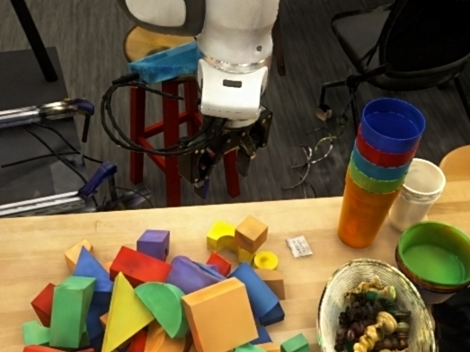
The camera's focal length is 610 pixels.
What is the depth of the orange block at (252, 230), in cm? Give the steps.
Actual size: about 5.1 cm
Edges: (241, 248), (259, 220)
Size in the image = sqrt((259 - 241)^2 + (248 - 220)^2) = 33 px
Depth = focal length * actual size / size in the image = 610 * 5.1 / 33 = 94.3 cm
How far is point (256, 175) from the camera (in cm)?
245.1
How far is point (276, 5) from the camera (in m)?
0.653
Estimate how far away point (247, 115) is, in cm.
66.3
